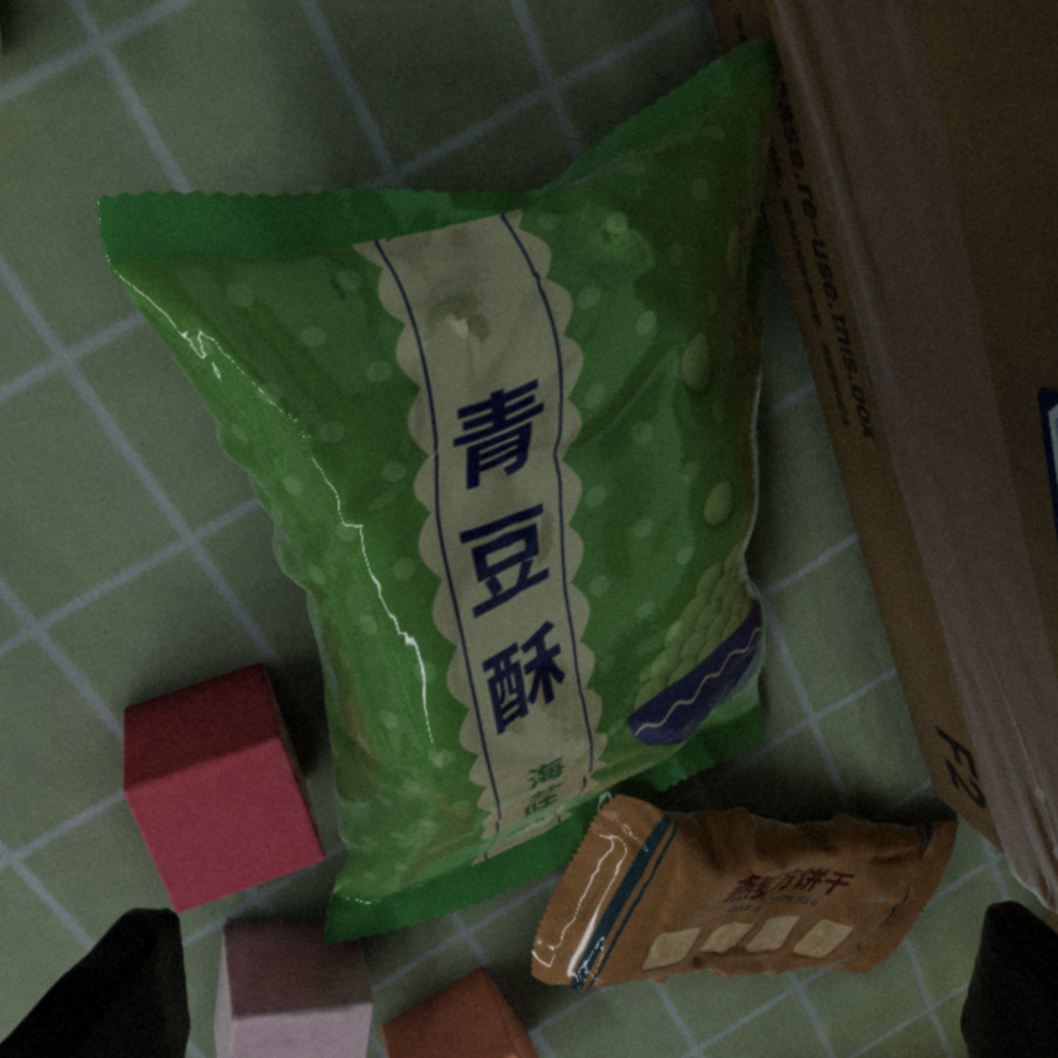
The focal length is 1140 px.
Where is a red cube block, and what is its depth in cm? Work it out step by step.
Position in the image: (229, 773)
Edge pixels: (179, 689), (250, 887)
Apparent size = sqrt((250 - 179)**2 + (887 - 689)**2) = 210 px
Actual size ~ 4.9 cm
Distance = focal length * actual size / apparent size = 1140 * 4.9 / 210 = 26.6 cm
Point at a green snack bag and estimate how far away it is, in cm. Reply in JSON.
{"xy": [429, 456], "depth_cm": 19.5}
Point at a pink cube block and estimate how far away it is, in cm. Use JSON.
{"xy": [270, 1023], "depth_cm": 27.6}
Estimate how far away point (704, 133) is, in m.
0.210
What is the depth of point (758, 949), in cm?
34.2
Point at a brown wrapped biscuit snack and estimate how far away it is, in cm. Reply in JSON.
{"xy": [789, 902], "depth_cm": 33.5}
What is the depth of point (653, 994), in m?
0.360
